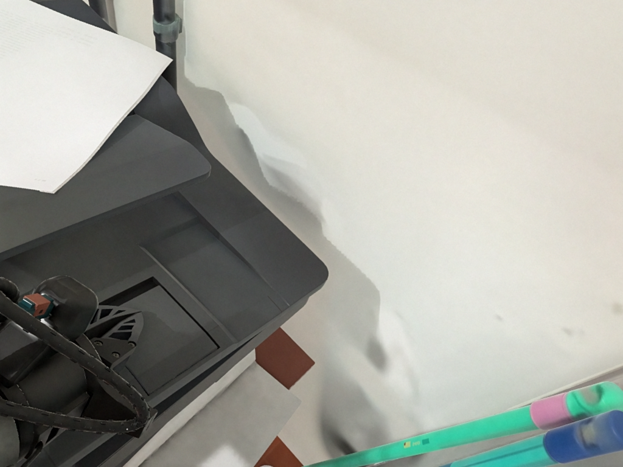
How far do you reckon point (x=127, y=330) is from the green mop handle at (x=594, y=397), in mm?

369 millimeters

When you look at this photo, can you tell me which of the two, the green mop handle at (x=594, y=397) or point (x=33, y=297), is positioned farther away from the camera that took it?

The green mop handle at (x=594, y=397)

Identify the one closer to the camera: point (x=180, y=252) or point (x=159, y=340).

Point (x=159, y=340)

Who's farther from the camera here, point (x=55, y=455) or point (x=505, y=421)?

Point (x=505, y=421)

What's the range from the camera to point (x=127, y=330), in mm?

376 millimeters

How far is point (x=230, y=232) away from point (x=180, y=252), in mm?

60 millimeters

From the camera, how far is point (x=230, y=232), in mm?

534 millimeters

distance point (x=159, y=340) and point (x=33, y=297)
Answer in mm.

174 millimeters

